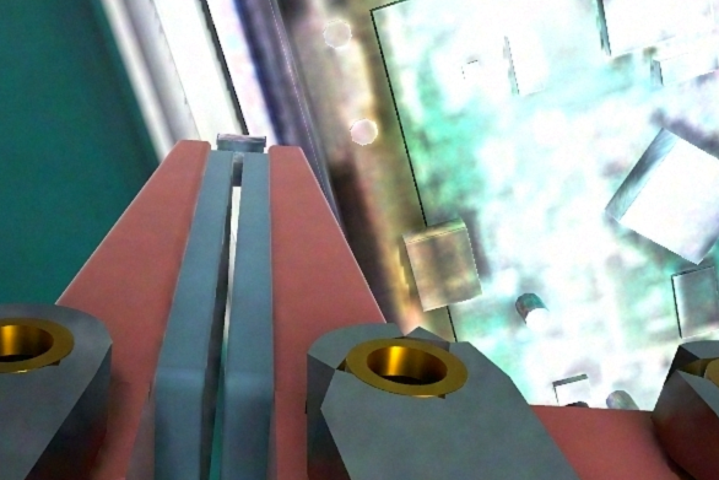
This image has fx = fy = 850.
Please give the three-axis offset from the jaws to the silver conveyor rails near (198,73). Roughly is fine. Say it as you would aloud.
One centimetre left; one centimetre up; five centimetres forward

